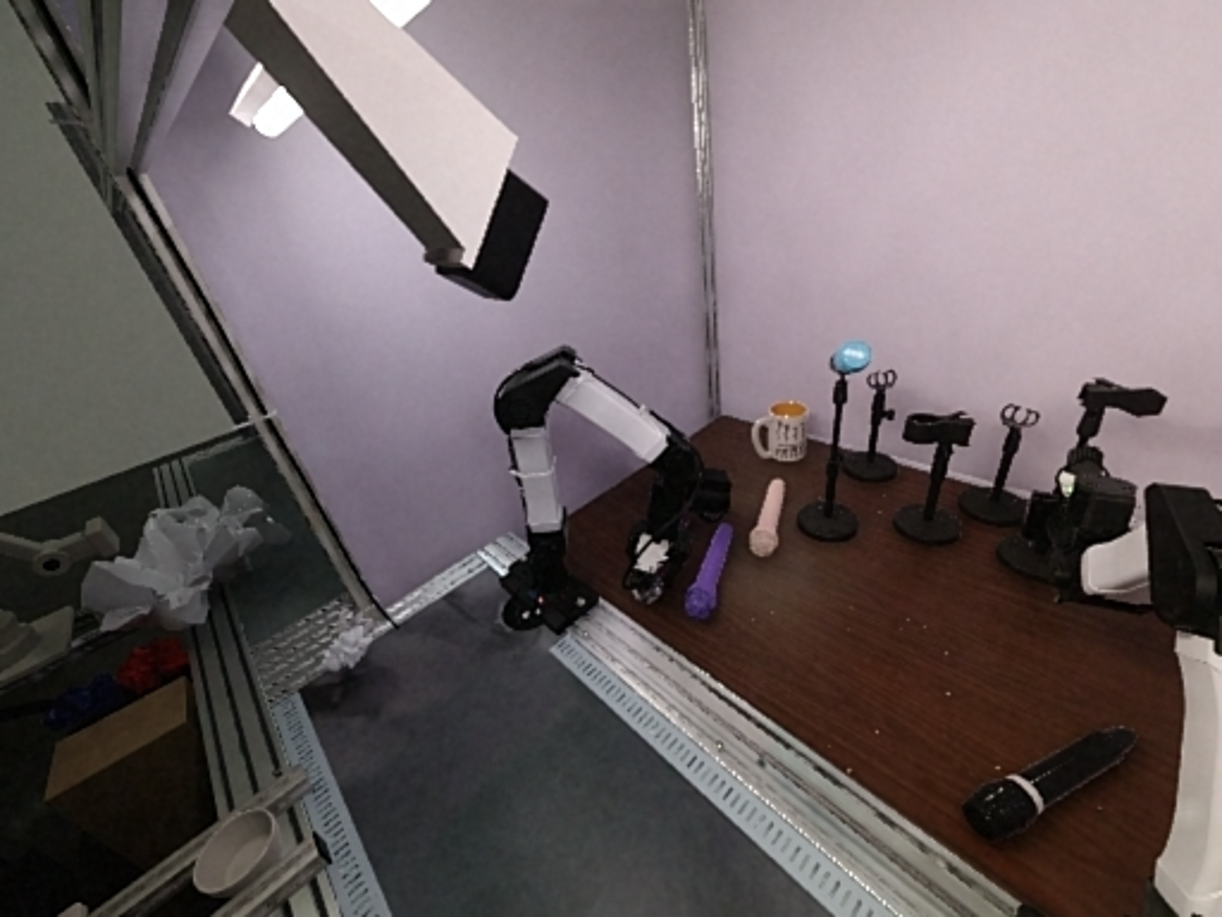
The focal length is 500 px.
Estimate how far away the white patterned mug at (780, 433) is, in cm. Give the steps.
Physical span: about 14.4 cm
Edges: (780, 401), (780, 460)
Span in pixels = 460 - 401 = 59 px
Depth = focal length * physical span / span in pixels = 500 * 14.4 / 59 = 122.0 cm
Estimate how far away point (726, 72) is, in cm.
106.0
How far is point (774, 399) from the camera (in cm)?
134.2
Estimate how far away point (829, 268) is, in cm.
108.4
